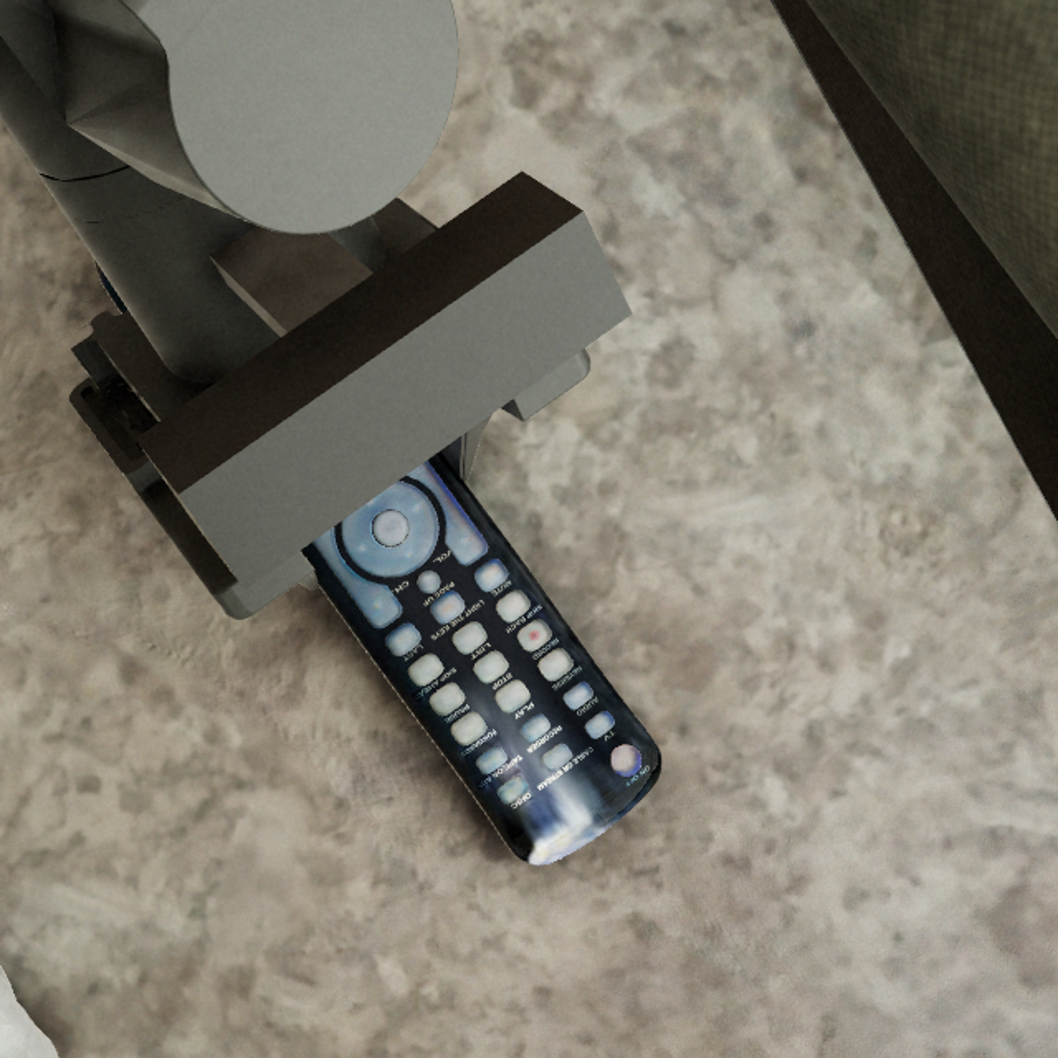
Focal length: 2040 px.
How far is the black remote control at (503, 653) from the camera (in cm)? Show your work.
Actual size ≈ 4.8 cm
Edge pixels: (415, 718), (560, 612)
Size in the image = √((560 - 415)² + (718 - 612)²) = 180 px
Distance from the camera = focal length × actual size / size in the image = 2040 × 4.8 / 180 = 54.4 cm
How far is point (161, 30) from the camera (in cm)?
32.5
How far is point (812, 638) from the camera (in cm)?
57.5
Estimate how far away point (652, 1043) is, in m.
0.56
